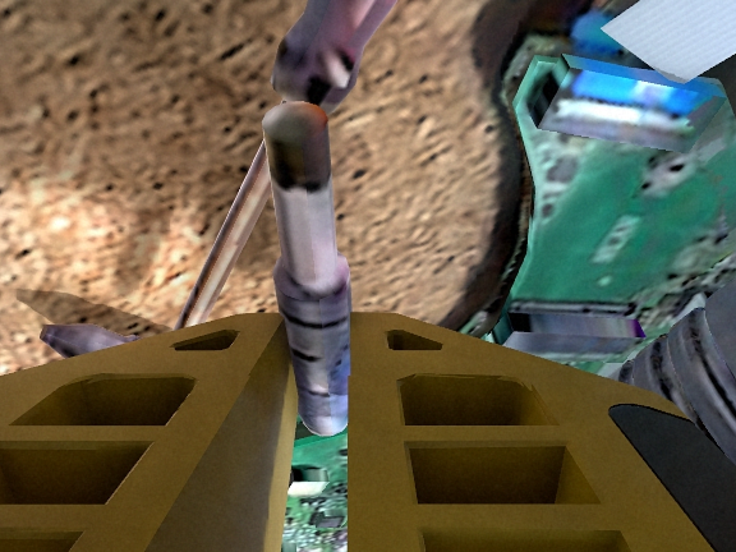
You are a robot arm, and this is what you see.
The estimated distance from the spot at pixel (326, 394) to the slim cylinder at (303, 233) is 26 mm.
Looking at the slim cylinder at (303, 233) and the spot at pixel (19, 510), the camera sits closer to the spot at pixel (19, 510).
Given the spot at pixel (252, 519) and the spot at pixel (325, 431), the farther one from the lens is the spot at pixel (325, 431).
